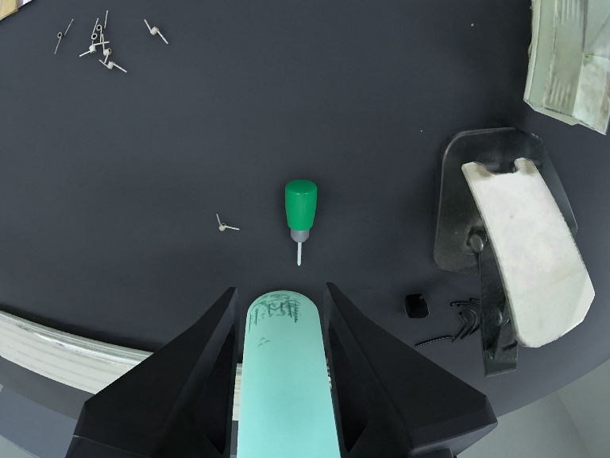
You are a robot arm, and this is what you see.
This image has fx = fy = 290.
| camera depth of the point at (104, 49) | 12 cm |
| depth of the teal water bottle at (283, 392) | 14 cm |
| measured depth of the point at (179, 339) | 7 cm |
| sensor-to-point at (145, 20) distance | 11 cm |
| measured depth of the point at (280, 404) | 14 cm |
| depth to the point at (362, 320) | 8 cm |
| measured depth of the point at (507, 337) | 14 cm |
